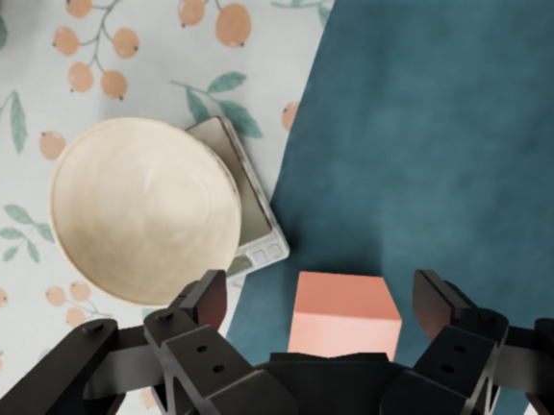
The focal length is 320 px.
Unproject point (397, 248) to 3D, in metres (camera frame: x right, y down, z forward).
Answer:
(0.102, 0.034, 0.260)

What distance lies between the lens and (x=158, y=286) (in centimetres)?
23.0

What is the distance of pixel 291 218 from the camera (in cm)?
26.7

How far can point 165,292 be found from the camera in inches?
8.84

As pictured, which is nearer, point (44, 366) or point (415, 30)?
point (44, 366)

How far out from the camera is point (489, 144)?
233 millimetres

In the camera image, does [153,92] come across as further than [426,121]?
Yes

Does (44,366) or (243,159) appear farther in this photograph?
(243,159)

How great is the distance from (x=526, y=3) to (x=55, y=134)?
37.1 centimetres

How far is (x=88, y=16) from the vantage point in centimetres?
25.5

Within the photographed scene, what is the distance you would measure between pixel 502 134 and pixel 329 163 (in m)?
0.14

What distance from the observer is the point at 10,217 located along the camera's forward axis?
30.1cm

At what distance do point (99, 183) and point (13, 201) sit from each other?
122mm

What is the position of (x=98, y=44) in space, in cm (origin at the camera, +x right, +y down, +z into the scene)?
(-13.4, -12.4, 25.9)

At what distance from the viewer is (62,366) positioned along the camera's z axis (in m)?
0.08

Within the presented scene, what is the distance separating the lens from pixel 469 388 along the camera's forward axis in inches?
2.38

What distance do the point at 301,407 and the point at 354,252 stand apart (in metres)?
0.21
